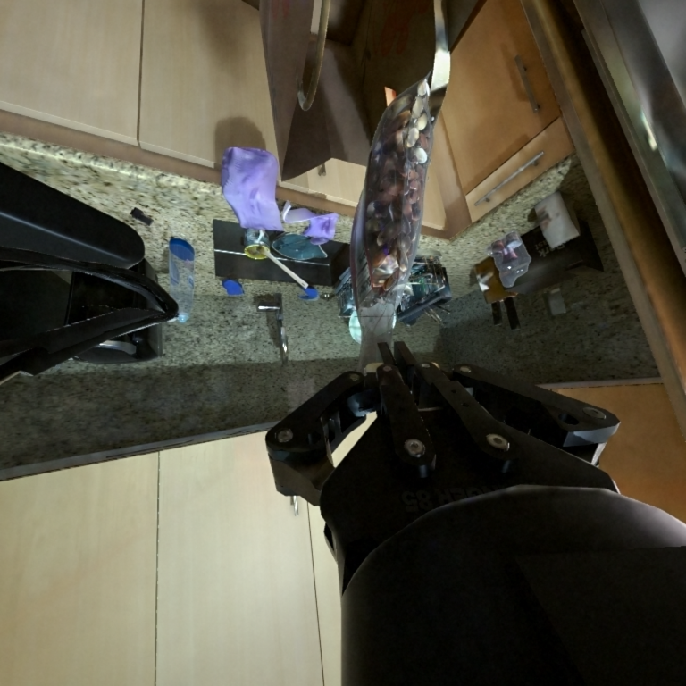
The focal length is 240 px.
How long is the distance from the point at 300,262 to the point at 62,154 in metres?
0.768

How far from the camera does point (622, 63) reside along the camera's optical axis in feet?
1.553

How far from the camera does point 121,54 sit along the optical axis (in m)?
0.556

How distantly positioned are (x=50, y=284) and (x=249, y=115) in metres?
0.760

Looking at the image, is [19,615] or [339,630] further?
[339,630]

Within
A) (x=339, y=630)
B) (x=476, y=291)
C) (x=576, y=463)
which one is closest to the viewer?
(x=576, y=463)

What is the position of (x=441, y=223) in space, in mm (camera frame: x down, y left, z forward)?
(-484, -401, 973)

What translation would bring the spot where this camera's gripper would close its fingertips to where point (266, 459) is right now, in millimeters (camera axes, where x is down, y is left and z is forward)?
(357, 272, 577)

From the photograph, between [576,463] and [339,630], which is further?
[339,630]

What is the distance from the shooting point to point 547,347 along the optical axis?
1138 mm

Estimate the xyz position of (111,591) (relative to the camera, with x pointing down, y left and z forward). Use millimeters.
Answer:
(569, 530, 548)

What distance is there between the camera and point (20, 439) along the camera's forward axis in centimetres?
73.0

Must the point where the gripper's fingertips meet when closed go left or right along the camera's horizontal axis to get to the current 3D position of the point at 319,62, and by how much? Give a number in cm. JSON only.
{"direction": "left", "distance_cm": 5.3}

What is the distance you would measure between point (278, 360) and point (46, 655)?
2.953 feet

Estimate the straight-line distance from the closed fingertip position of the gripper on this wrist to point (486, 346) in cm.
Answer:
146.2

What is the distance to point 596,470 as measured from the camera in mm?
70

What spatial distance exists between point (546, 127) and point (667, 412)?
85.7 cm

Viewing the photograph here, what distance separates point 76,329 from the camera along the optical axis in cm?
8.5

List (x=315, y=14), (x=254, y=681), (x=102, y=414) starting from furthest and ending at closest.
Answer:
(x=102, y=414)
(x=254, y=681)
(x=315, y=14)

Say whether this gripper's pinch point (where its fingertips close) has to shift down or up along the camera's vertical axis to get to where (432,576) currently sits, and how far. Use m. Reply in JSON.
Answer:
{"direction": "down", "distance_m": 0.026}

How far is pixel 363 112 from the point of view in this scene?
41.9 centimetres

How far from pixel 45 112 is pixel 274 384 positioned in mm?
936

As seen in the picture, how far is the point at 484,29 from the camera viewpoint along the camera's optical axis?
2.708ft

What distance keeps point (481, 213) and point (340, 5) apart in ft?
2.180

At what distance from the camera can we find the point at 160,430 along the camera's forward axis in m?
0.881

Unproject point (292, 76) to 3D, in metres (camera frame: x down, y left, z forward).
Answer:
(-0.301, 0.057, 0.271)

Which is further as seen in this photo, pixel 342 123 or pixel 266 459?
pixel 266 459
